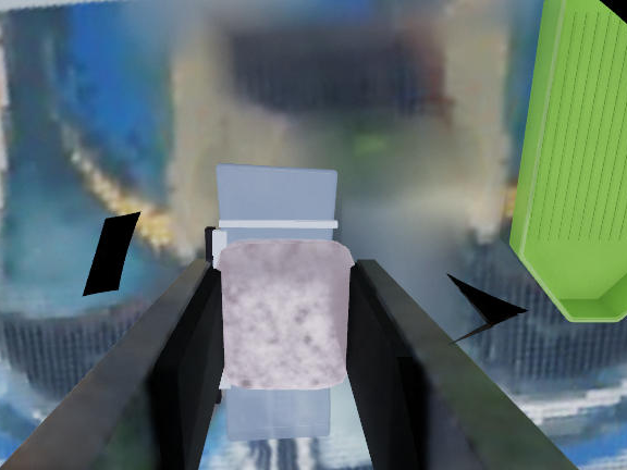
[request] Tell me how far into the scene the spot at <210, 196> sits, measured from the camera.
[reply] Its depth is about 4 in.
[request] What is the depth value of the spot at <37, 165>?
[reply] Somewhere near 4 in.
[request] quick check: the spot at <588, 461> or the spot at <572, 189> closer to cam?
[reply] The nearer one is the spot at <572, 189>.
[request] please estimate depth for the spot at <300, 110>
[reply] Maybe 4 in.
